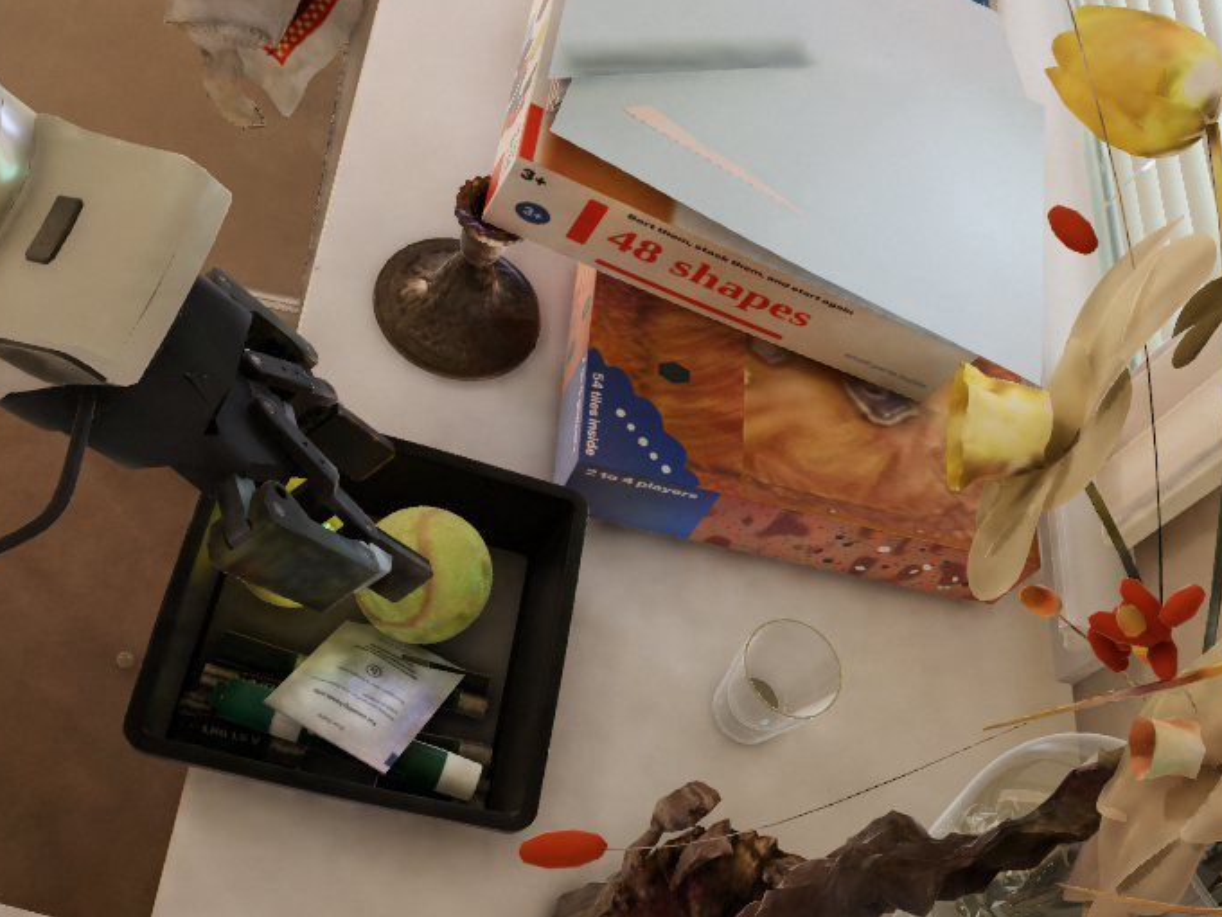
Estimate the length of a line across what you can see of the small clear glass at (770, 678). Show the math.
Actual size: about 4.9 cm
Edge pixels: (749, 635), (795, 727)
Size in the image = sqrt((795 - 749)^2 + (727 - 635)^2) = 103 px
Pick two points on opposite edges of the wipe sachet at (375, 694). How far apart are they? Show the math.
Actual size: about 6.2 cm
Edge pixels: (311, 656), (425, 723)
Size in the image = sqrt((425 - 311)^2 + (723 - 656)^2) = 132 px
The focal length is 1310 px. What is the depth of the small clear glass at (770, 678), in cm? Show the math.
Distance = focal length * actual size / size in the image = 1310 * 4.9 / 103 = 62.3 cm
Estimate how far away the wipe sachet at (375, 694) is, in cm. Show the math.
Distance = focal length * actual size / size in the image = 1310 * 6.2 / 132 = 61.5 cm
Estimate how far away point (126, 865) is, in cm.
153.0
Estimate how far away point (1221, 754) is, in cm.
31.8
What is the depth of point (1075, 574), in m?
0.699
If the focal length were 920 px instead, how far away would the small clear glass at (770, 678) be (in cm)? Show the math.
Distance = focal length * actual size / size in the image = 920 * 4.9 / 103 = 43.8 cm
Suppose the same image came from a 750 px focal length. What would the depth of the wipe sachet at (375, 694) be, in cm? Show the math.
Distance = focal length * actual size / size in the image = 750 * 6.2 / 132 = 35.2 cm
